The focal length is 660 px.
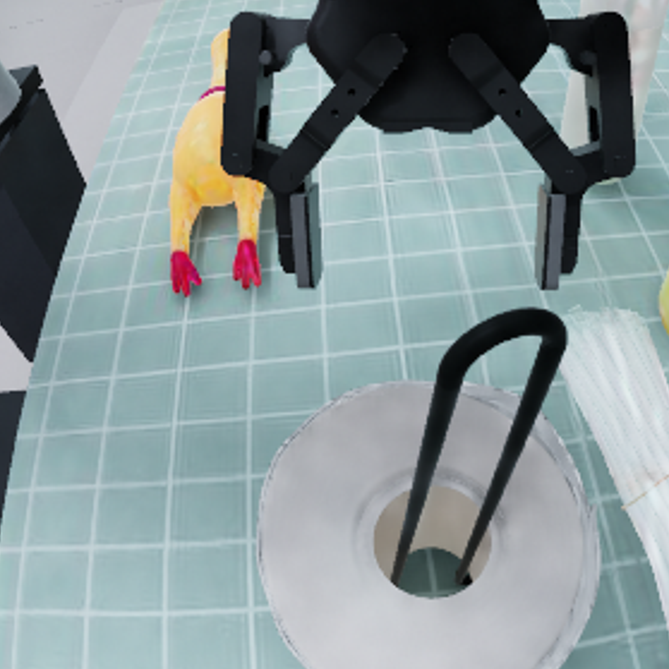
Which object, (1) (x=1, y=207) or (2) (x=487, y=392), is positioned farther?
(1) (x=1, y=207)

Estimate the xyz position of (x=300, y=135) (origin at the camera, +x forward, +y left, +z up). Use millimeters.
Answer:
(222, 13, 69)

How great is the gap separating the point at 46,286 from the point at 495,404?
26.06 inches

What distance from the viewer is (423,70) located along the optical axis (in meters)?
0.207

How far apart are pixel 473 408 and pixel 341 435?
5.0 centimetres

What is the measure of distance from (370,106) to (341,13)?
0.034 meters

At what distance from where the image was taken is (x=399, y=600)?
208 mm

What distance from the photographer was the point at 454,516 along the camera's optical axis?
0.255 metres

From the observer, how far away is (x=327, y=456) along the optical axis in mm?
238

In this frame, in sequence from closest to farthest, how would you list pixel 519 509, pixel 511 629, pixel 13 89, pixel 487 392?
pixel 511 629 → pixel 519 509 → pixel 487 392 → pixel 13 89

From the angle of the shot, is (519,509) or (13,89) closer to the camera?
(519,509)

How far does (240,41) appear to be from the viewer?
0.690 feet

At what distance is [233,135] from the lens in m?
0.225

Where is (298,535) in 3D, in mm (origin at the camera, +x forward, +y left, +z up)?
(224, 14, -71)

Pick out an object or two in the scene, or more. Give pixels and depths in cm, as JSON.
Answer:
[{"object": "rubber chicken", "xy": [188, 176], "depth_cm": 46.6}, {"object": "black toilet paper holder", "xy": [463, 348], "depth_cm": 10.7}]

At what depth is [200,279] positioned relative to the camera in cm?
44.8

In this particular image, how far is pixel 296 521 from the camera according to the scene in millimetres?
227

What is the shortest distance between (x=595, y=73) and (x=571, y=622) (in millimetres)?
188
